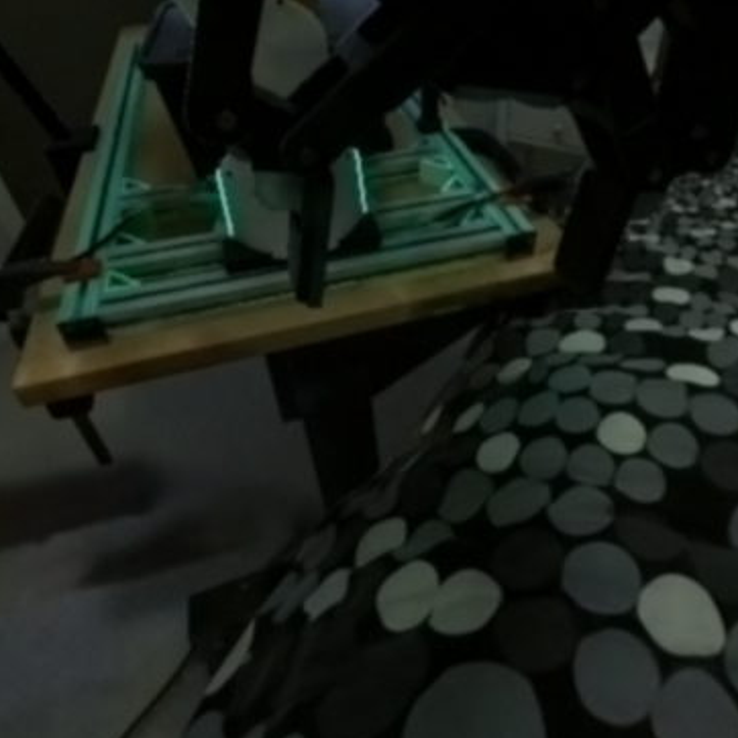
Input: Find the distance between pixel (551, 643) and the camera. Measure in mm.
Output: 416 millimetres or so.
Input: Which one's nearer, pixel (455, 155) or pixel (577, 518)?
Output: Looks like pixel (577, 518).
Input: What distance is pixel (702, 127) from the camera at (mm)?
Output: About 146 millimetres.
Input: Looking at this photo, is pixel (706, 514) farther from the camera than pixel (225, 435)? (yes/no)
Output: no
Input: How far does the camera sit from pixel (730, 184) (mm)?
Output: That's 757 millimetres.
